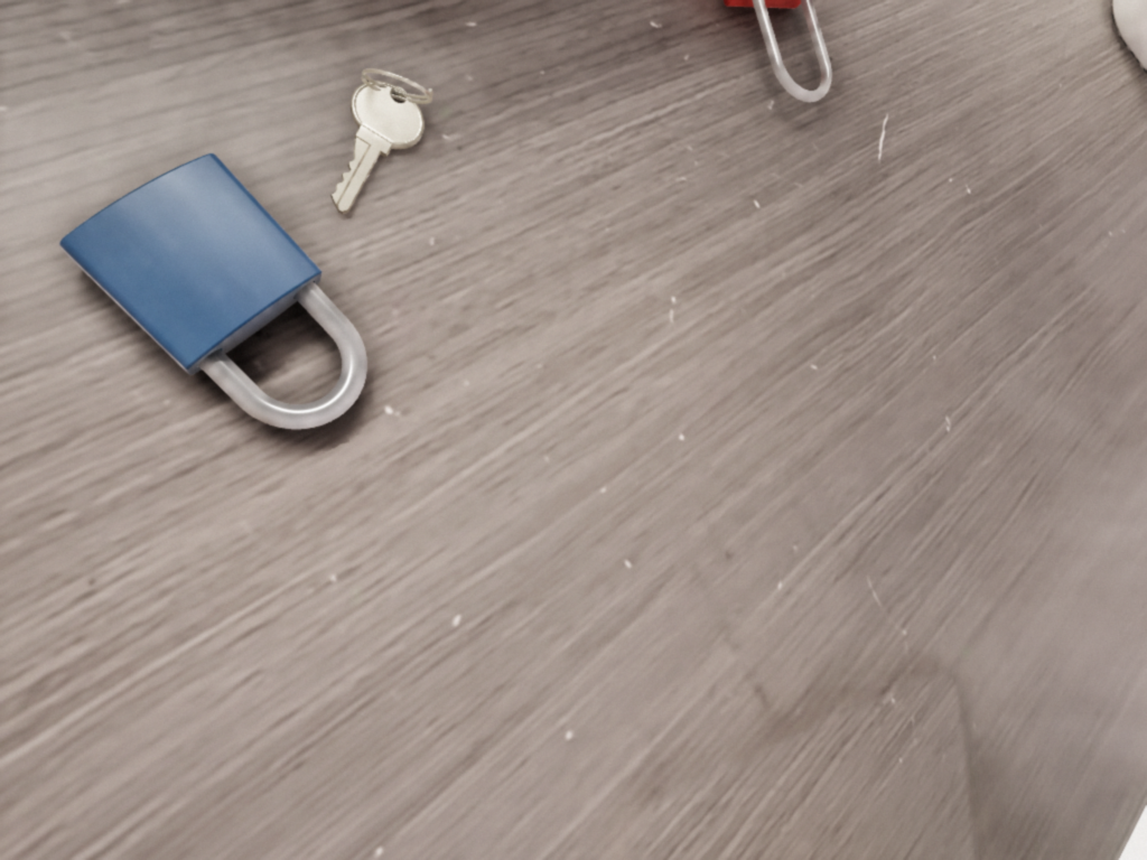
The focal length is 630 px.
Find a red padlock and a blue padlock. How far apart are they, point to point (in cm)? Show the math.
Red padlock: at (784, 78), depth ≈ 22.7 cm
Blue padlock: at (182, 282), depth ≈ 13.4 cm
Gap in the image plane ≈ 18.5 cm
Depth gap = 22.7 - 13.4 = 9.3 cm
Distance = √(gap in the image plane² + depth gap²) = √(18.5² + 9.3²) = 20.7 cm
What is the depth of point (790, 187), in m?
0.239
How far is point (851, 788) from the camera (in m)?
0.218
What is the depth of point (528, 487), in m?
0.179
